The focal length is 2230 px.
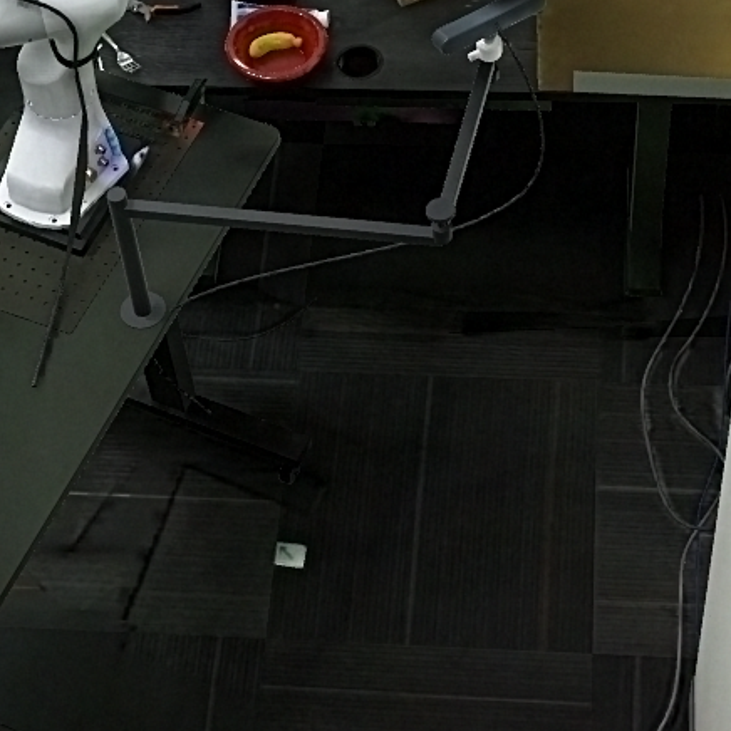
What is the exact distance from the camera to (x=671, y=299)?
4448mm

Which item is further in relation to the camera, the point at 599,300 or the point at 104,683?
the point at 599,300

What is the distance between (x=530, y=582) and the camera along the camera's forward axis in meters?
4.096

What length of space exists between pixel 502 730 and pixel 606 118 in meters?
1.442

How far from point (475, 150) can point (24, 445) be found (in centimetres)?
174.7

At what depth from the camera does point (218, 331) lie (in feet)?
14.649

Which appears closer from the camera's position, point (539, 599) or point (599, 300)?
point (539, 599)

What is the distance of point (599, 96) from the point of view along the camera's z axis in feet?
12.514

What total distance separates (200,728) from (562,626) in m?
0.677

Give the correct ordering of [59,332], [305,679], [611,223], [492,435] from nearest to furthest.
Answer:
[59,332]
[305,679]
[492,435]
[611,223]

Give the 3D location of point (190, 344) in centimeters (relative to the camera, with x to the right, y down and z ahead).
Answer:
(-35.0, -4.2, 445.0)

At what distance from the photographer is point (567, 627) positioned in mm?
4039

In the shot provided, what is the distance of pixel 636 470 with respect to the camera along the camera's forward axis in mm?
4223

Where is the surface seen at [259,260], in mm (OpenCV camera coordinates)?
(-218, -215, 4562)

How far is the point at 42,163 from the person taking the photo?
3.366 meters

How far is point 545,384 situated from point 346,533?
506 millimetres

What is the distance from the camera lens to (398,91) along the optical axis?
3.843m
